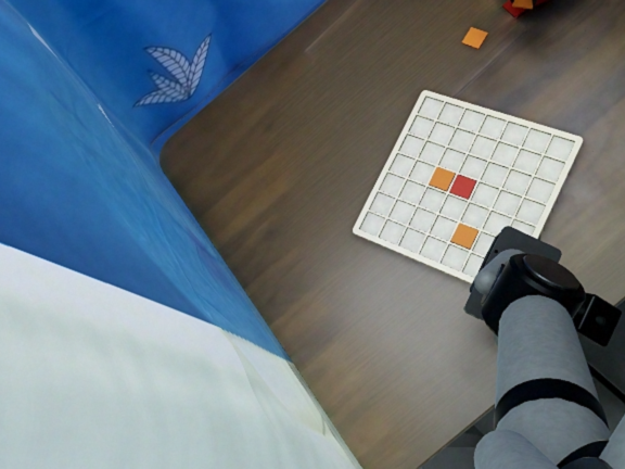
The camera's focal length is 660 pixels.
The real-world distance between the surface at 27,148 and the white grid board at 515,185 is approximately 563 mm.
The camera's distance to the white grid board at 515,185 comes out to 822 mm.
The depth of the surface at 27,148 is 527 mm.
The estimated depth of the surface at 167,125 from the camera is 1093 mm.
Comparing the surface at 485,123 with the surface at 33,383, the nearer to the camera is the surface at 33,383.
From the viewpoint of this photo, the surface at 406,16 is 950 mm away.
